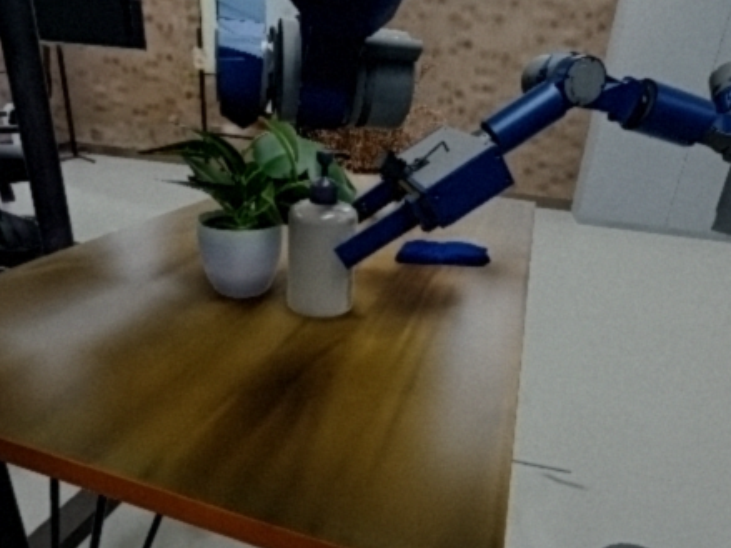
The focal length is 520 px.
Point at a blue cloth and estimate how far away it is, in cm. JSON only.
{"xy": [455, 254], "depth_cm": 74.5}
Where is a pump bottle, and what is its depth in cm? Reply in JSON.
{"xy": [330, 227], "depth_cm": 52.9}
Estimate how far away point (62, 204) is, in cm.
87.5
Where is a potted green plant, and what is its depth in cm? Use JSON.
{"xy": [283, 162], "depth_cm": 56.1}
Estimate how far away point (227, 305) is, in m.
0.584
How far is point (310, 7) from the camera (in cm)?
24.9
